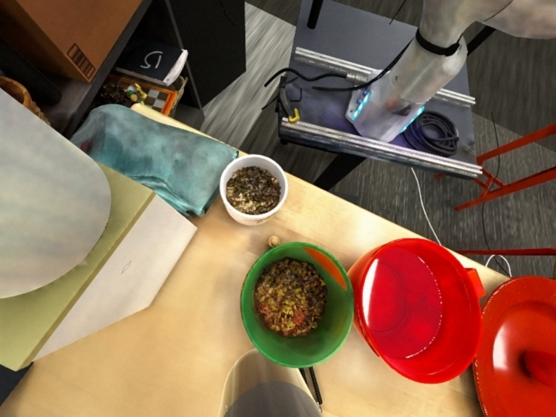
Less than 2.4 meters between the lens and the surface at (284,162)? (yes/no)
yes
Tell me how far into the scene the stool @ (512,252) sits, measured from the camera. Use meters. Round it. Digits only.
0.99
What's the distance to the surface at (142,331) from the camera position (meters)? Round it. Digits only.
0.24
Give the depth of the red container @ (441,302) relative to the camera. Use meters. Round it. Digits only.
0.26
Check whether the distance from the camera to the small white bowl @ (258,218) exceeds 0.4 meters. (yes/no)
no
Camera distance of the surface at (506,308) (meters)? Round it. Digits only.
0.30
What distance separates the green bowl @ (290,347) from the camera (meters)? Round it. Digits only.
0.22
